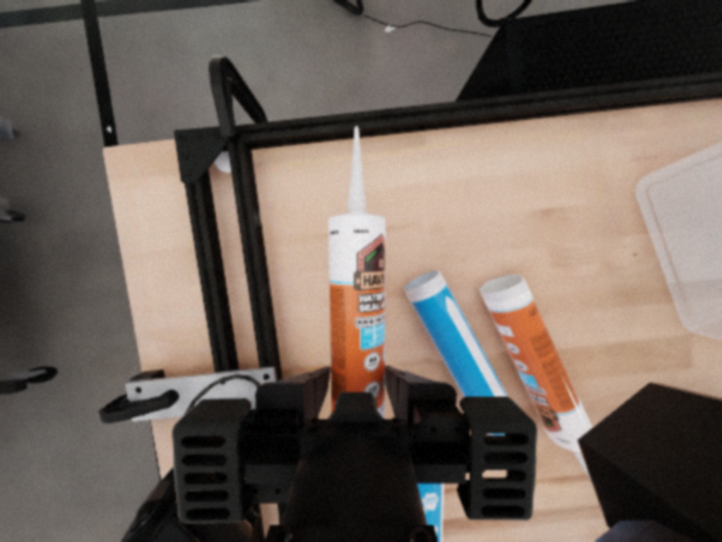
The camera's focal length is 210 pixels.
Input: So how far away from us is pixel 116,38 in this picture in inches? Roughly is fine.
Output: That's 41 inches.
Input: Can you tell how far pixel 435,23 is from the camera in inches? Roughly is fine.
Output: Depth: 41 inches.
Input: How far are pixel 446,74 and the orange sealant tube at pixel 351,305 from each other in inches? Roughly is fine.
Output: Around 55 inches, point to point.
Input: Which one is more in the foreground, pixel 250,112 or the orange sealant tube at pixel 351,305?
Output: It's the orange sealant tube at pixel 351,305.
